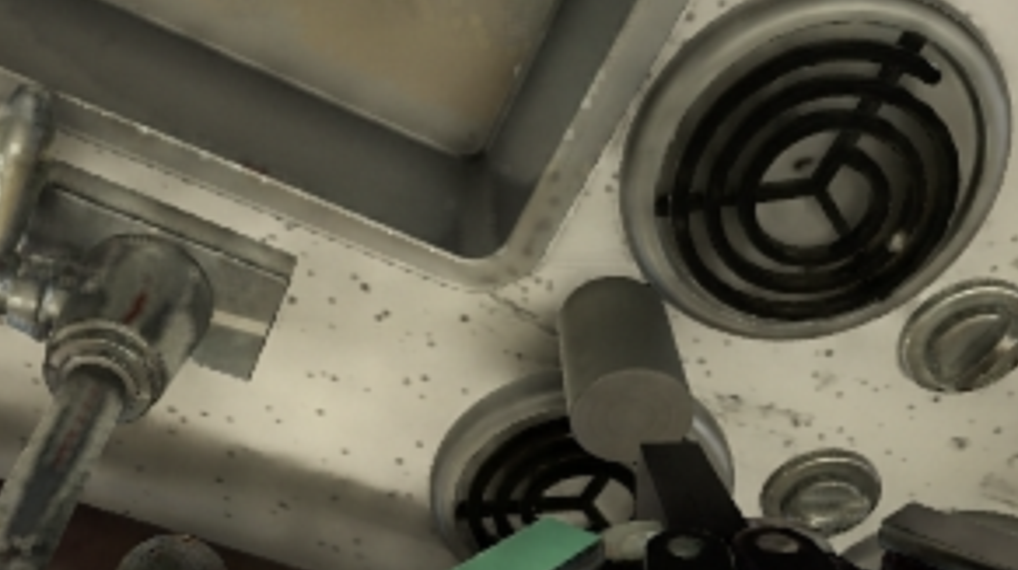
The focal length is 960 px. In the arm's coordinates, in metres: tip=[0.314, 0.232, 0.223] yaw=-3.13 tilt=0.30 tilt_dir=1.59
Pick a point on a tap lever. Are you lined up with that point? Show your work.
Tap lever: pixel (22, 131)
Going straight down, the gripper lands at: (569, 78)
Gap right in the image: about -0.172 m
Gap up in the image: about 0.005 m, after correcting for the viewing angle (in raw pixels, the point is below the landing spot)
Image right, in the arm's axes = (cos(yaw), sin(yaw)) = (cos(-3.13), sin(-3.13)) = (-1.000, -0.012)
Image up, in the arm's axes = (-sin(yaw), cos(yaw)) = (0.012, -1.000)
Move = gap right * image right + gap up * image up = -0.172 * (-1.000, -0.012) + 0.005 * (0.012, -1.000) = (0.172, -0.003) m
Goal = tip + move = (0.314, 0.232) + (0.172, -0.003) = (0.486, 0.229) m
Distance to move = sqrt(0.172^2 + (-0.003)^2) = 0.172 m
Lined up (within 0.02 m)? 0.172 >= 0.02, so no
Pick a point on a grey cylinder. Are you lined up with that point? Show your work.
Grey cylinder: pixel (606, 344)
Going straight down, the gripper lands at: (569, 78)
Gap right in the image: about 0.010 m
Gap up in the image: about -0.071 m
Image right, in the arm's axes = (cos(yaw), sin(yaw)) = (cos(-3.13), sin(-3.13)) = (-1.000, -0.012)
Image up, in the arm's axes = (-sin(yaw), cos(yaw)) = (0.012, -1.000)
Move = gap right * image right + gap up * image up = 0.010 * (-1.000, -0.012) + (-0.071) * (0.012, -1.000) = (-0.011, 0.071) m
Goal = tip + move = (0.314, 0.232) + (-0.011, 0.071) = (0.303, 0.303) m
Distance to move = sqrt((-0.011)^2 + 0.071^2) = 0.072 m
Lined up (within 0.02 m)? 0.072 >= 0.02, so no
